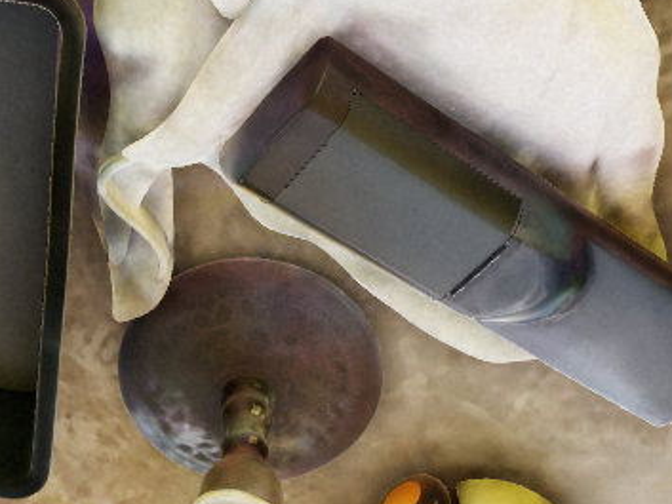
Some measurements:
the spot at pixel (332, 282) camera depth (cm)	39
d(the spot at pixel (309, 324), the spot at pixel (90, 33)) (cm)	12
more distant: the spot at pixel (309, 324) or the spot at pixel (56, 257)	spot at pixel (309, 324)
distance from camera to the spot at pixel (10, 96) (cm)	35
the spot at pixel (476, 128) camera distance (cm)	34
camera range to the spot at pixel (320, 59) (cm)	31
